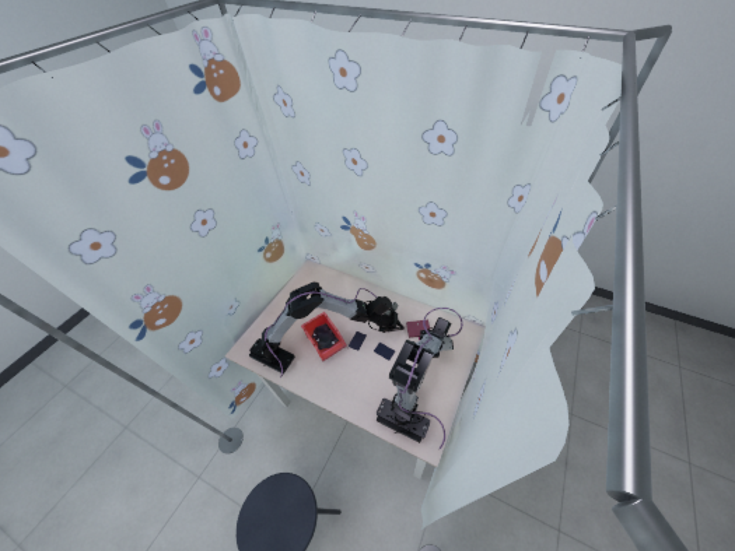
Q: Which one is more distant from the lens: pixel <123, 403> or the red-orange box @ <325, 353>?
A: pixel <123, 403>
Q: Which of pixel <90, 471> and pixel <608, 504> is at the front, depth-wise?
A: pixel <608, 504>
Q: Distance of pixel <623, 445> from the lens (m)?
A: 0.18
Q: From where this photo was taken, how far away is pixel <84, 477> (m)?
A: 1.95
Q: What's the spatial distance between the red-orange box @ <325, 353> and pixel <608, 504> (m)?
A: 1.65
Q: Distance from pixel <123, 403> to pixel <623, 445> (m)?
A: 2.71
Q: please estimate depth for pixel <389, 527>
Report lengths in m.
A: 1.67
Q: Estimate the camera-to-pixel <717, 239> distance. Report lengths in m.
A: 1.72
